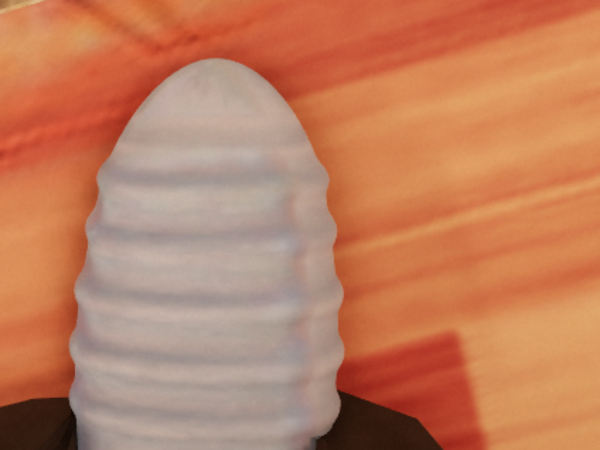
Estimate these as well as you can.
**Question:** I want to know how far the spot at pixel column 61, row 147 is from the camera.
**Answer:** That's 0.106 m.

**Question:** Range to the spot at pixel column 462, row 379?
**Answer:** The camera is 0.116 m from the spot at pixel column 462, row 379.

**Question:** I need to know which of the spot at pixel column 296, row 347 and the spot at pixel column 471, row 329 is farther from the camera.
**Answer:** The spot at pixel column 471, row 329, it's more distant.

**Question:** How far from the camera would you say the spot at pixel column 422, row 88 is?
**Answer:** Looks like 0.107 m.

